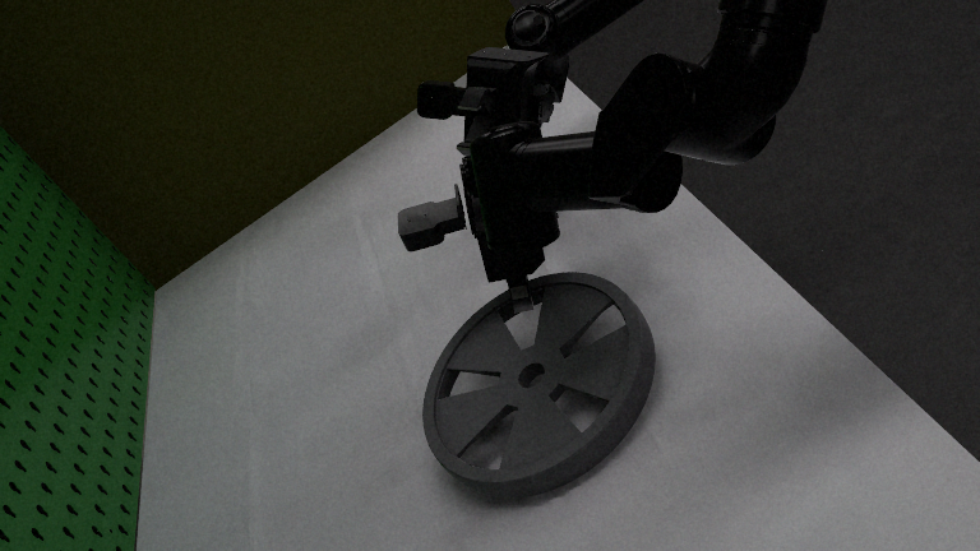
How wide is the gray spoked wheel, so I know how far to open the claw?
28.5 cm
